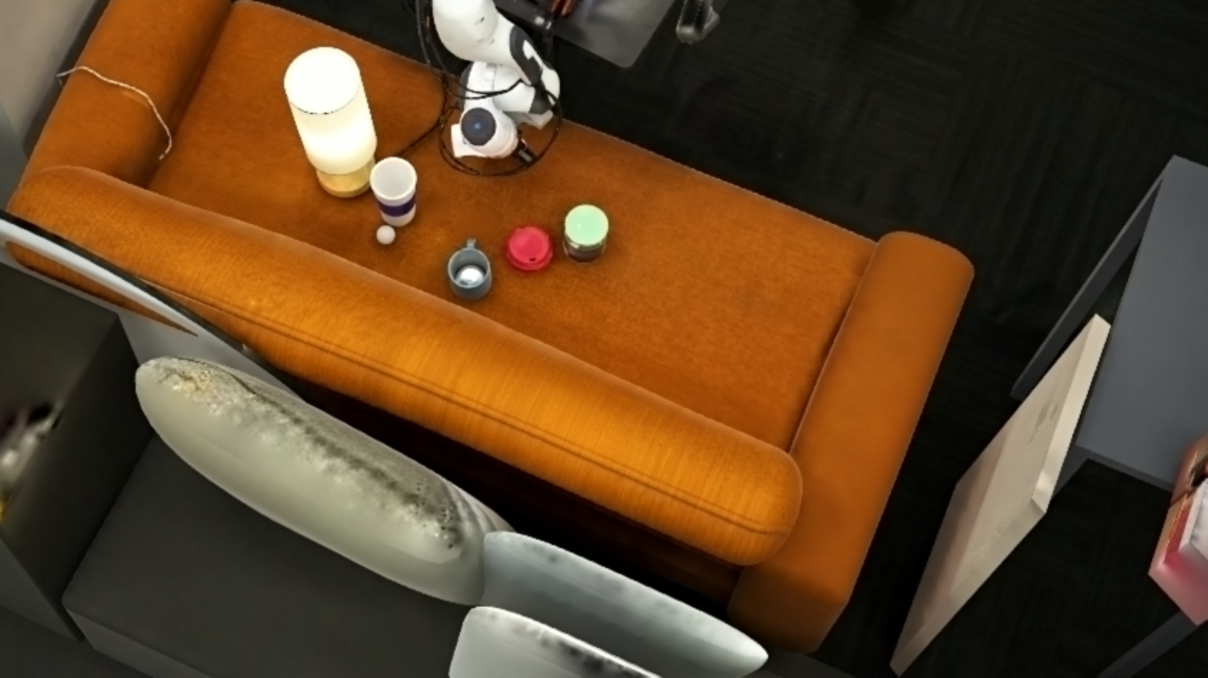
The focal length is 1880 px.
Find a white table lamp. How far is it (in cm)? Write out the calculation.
Location: (346, 133)
Edges: (300, 133), (369, 110)
Span in pixels = sqrt((369 - 300)^2 + (133 - 110)^2) = 73 px
Real span ≈ 13.9 cm
Depth = focal length * real span / span in pixels = 1880 * 13.9 / 73 = 358.0 cm
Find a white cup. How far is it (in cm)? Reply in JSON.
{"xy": [400, 191], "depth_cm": 378.2}
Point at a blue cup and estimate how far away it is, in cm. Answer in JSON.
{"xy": [461, 267], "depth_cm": 372.8}
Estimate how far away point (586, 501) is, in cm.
368.5
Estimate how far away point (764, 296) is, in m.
3.708
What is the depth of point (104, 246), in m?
3.315
